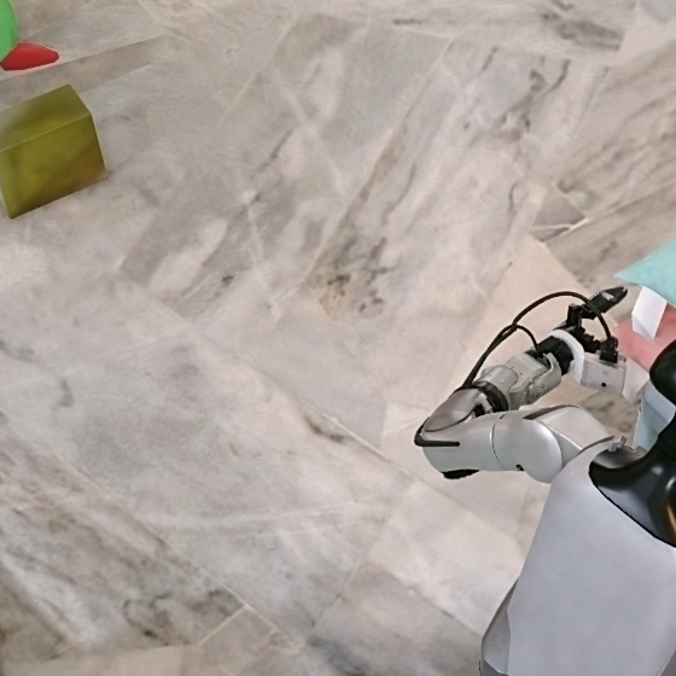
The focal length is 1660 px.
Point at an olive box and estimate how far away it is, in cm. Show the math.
Pixel: (39, 159)
Edges: (21, 102), (60, 198)
Apparent size = √((60 - 21)² + (198 - 102)²) = 104 px
Actual size ≈ 18.5 cm
Depth = focal length · actual size / apparent size = 1660 · 18.5 / 104 = 295.3 cm
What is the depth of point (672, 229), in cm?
287.2
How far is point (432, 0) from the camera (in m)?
3.346
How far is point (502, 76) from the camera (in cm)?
317.4
